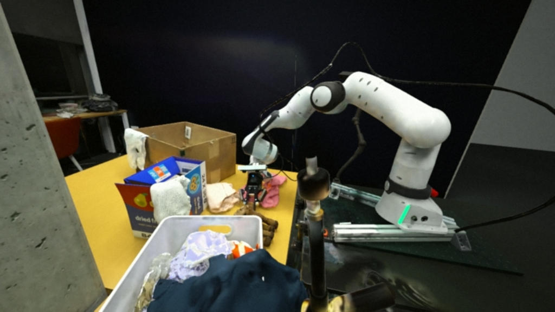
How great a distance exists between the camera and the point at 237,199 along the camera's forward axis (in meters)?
0.919

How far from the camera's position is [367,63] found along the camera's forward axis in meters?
0.677

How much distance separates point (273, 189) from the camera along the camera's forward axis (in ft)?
3.400

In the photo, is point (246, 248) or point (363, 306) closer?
point (363, 306)

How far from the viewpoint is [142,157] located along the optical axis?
995 millimetres

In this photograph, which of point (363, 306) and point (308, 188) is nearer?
point (308, 188)

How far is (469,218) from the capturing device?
2.709ft

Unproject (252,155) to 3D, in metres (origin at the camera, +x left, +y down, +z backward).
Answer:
(0.118, -0.004, -0.914)

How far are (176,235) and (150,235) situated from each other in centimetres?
16.7

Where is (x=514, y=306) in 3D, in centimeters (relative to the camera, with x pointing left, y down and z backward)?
(-60.0, 38.2, -48.1)

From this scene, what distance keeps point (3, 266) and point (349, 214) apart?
0.873 m

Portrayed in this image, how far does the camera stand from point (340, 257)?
0.579m

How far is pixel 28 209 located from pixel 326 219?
2.465 ft

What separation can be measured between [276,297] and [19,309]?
47.4 cm

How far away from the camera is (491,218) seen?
839 millimetres

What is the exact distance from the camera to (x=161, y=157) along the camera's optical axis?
93.6cm

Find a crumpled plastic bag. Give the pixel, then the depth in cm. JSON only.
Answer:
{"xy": [160, 270], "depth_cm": 44.6}

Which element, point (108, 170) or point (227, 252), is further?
point (108, 170)

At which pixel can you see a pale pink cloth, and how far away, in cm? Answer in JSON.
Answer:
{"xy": [215, 195], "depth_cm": 87.0}

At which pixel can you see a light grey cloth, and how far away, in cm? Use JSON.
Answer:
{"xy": [164, 195], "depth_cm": 58.6}
